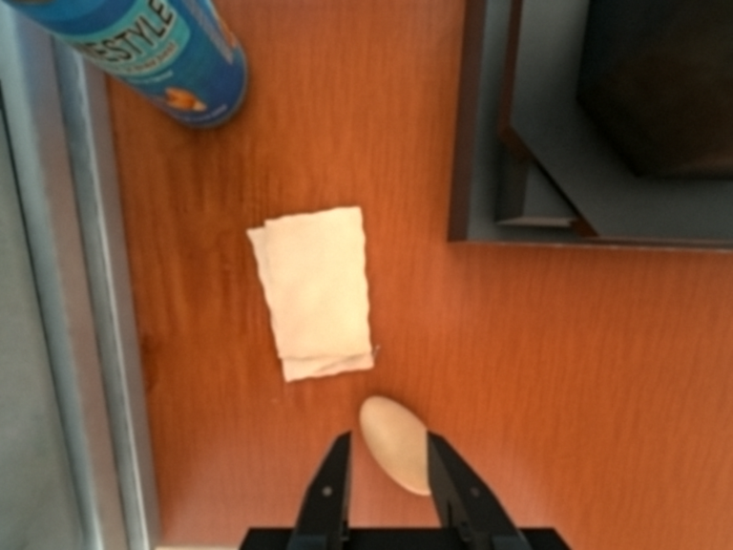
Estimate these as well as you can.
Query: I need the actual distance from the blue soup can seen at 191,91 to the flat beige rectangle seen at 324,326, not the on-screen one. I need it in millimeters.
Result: Approximately 159 mm.
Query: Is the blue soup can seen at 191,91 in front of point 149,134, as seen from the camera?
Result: Yes
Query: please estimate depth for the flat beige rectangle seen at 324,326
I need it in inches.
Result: Maybe 6.2 in.
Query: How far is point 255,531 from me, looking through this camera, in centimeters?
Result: The depth is 6.9 cm.
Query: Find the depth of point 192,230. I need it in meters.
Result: The depth is 0.156 m.
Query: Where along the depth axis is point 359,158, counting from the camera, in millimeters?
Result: It's roughly 148 mm from the lens.
